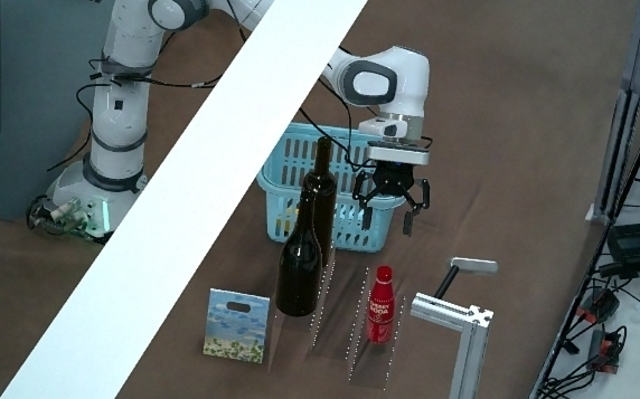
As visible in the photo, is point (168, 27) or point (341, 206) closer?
point (168, 27)

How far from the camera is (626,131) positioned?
15.962 ft

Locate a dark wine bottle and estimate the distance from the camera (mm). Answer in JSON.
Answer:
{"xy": [301, 268], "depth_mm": 4435}

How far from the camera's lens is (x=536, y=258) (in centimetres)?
494.8

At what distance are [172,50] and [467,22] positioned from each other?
74.3 centimetres

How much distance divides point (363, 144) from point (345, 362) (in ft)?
1.77

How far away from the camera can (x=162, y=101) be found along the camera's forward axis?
5.23m

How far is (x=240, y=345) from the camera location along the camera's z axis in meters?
4.61

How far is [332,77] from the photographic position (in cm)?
453.4

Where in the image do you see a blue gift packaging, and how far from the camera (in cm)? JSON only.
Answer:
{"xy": [246, 339], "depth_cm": 460.3}

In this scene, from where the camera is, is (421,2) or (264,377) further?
(421,2)

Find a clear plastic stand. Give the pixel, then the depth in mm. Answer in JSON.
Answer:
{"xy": [344, 288], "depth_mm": 4685}

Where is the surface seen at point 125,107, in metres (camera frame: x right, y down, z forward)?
(-0.393, -0.186, 4.579)

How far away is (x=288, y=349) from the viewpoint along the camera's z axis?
4.67m

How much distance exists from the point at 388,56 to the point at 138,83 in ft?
1.80

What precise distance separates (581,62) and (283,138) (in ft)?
3.04

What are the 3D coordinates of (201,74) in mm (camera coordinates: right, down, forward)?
(-277, -295, 5314)

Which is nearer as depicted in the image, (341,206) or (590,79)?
(341,206)

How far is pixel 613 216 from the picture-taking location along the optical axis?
5032mm

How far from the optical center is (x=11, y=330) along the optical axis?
4631 millimetres
